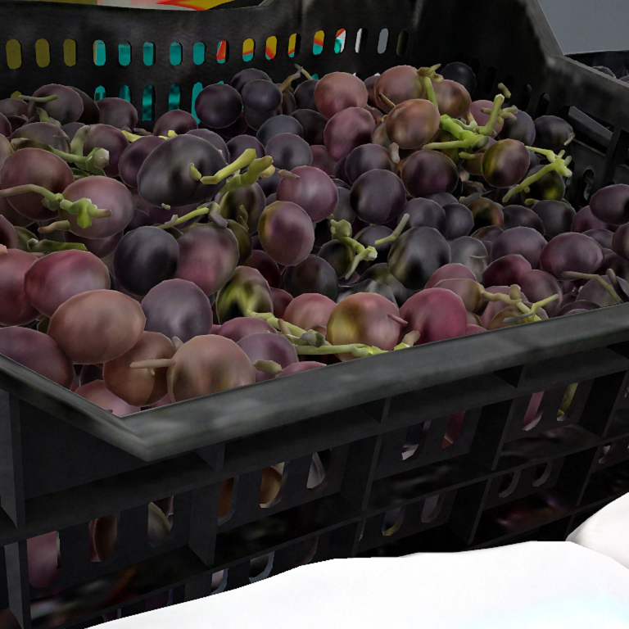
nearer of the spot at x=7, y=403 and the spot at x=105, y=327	The spot at x=7, y=403
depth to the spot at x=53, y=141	17.6 inches
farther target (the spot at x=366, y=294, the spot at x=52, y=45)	The spot at x=52, y=45
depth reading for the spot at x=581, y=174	23.7 inches
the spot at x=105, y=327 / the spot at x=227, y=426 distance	2.5 inches
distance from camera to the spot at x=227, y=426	9.8 inches
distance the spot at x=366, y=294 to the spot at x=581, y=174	11.0 inches
